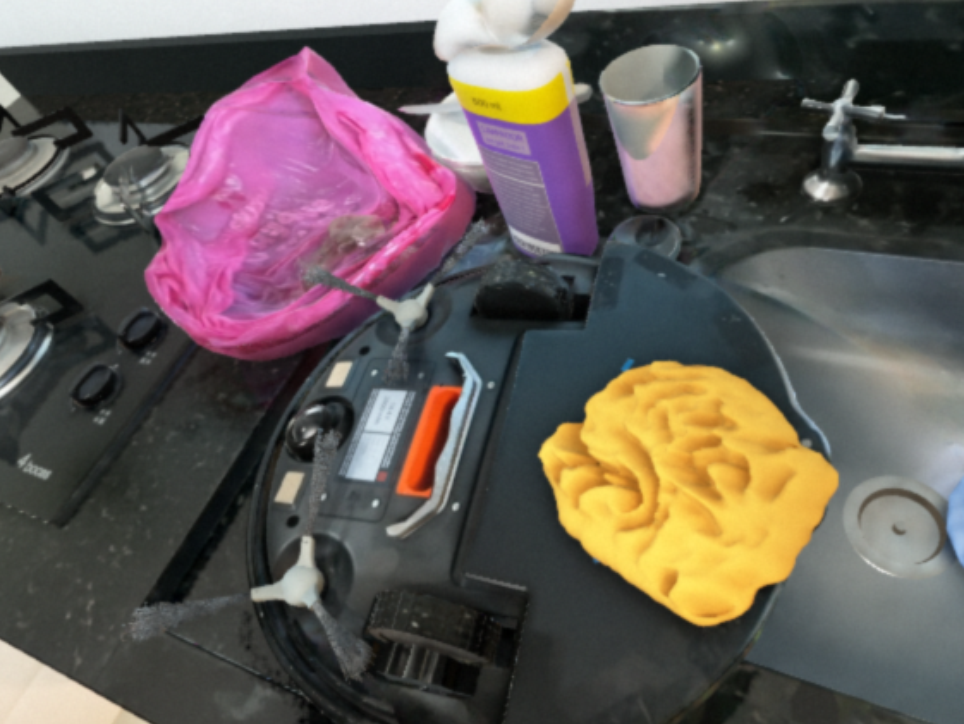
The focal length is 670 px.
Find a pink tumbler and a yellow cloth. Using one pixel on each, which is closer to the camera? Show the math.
Pink tumbler: pixel (669, 119), depth ≈ 50.4 cm
Yellow cloth: pixel (700, 480), depth ≈ 34.3 cm
Depths: 34.3 < 50.4
Answer: yellow cloth
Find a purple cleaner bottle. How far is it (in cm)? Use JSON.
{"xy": [502, 42], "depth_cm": 43.2}
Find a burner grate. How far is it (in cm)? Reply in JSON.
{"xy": [145, 219], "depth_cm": 70.4}
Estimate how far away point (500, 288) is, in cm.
44.3
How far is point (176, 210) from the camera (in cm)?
58.8
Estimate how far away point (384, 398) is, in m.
0.45
